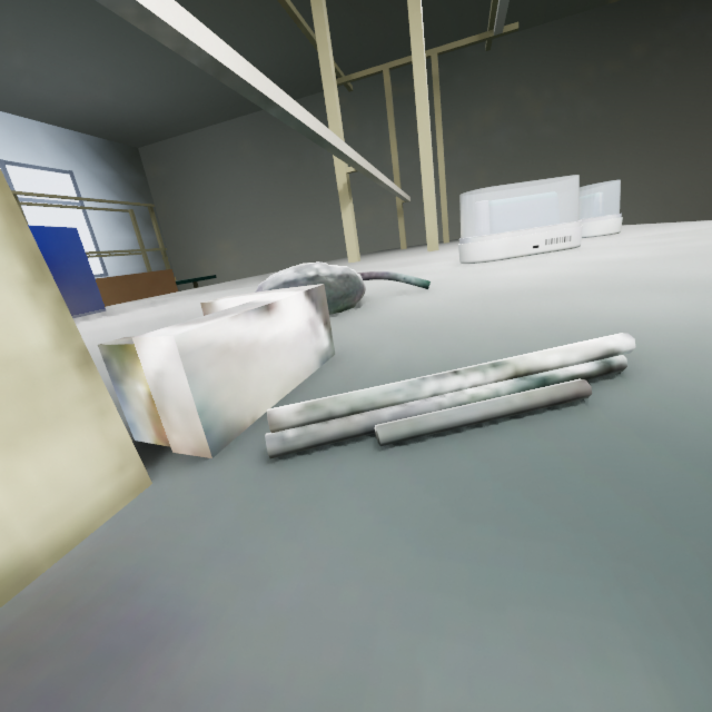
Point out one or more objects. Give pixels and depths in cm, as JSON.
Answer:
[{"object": "translucent white container", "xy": [595, 230], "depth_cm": 67.1}]

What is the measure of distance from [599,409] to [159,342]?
102mm

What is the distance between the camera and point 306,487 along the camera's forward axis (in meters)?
0.069

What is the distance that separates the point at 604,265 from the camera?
0.299m

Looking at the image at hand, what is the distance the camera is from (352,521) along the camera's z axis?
0.058 meters

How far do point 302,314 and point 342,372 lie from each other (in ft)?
0.086

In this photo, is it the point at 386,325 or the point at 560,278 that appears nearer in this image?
the point at 386,325

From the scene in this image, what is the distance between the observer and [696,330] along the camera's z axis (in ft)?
0.391

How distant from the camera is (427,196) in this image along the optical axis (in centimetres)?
118.9

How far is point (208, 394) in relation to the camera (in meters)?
0.084

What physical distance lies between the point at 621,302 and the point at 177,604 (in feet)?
0.682

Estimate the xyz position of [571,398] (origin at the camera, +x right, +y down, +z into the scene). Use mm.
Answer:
(51, 10, 83)

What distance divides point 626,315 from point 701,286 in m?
0.071

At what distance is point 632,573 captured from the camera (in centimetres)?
4.3

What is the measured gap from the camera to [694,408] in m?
0.075

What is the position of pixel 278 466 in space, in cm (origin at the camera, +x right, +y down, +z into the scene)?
(-1.7, 2.5, 7.7)

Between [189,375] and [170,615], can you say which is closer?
[170,615]

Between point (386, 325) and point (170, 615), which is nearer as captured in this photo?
point (170, 615)
